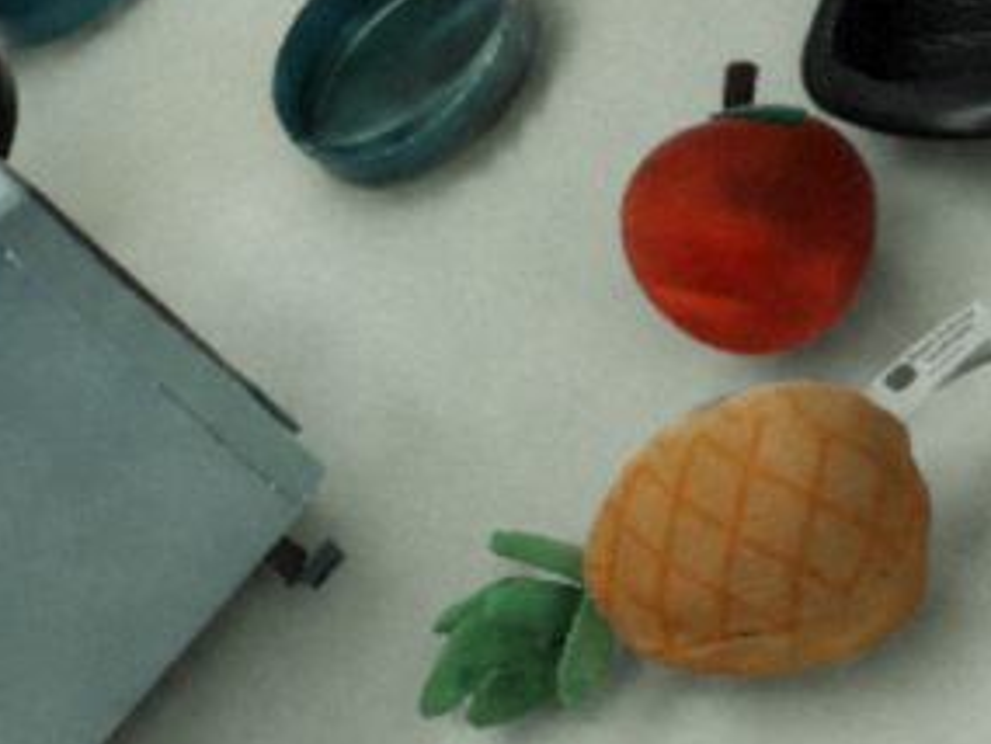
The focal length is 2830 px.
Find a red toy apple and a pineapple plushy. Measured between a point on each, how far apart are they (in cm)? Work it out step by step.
Red toy apple: at (721, 248), depth ≈ 87.6 cm
Pineapple plushy: at (818, 564), depth ≈ 80.5 cm
Difference in the image plane ≈ 10.0 cm
Depth difference = 87.6 - 80.5 = 7.1 cm
Total distance = √(difference in the image plane² + depth difference²) = √(10.0² + 7.1²) = 12.3 cm
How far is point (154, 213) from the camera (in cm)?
116.8
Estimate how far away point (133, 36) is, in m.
1.241
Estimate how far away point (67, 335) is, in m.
0.900
